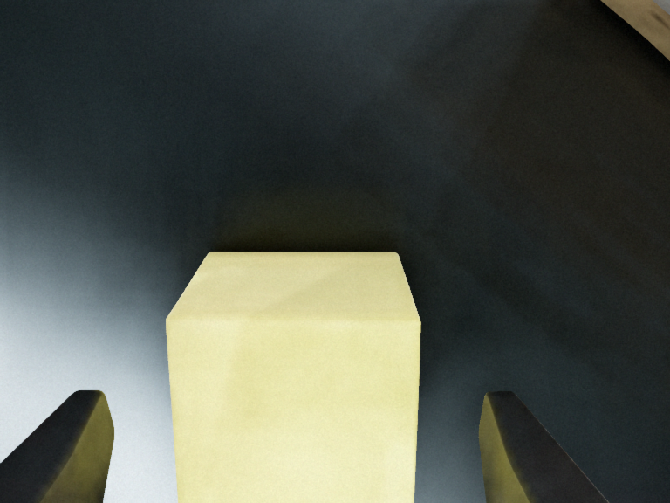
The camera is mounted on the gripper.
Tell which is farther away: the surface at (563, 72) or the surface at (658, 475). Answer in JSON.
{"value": "surface at (658, 475)"}
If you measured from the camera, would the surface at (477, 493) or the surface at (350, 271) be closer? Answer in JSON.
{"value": "surface at (350, 271)"}
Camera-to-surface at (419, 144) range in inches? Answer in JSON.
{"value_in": 4.9}
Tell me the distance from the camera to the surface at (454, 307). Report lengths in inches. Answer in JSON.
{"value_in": 5.2}
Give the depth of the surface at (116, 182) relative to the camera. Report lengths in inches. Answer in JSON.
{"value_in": 5.0}
